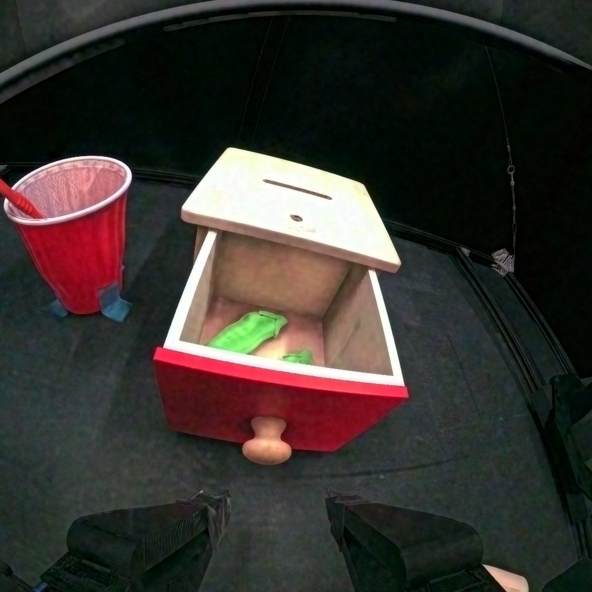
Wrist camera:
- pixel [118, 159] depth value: 36.8 cm.
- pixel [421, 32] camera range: 26.2 cm.
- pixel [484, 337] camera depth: 35.6 cm.
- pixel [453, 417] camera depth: 24.3 cm.
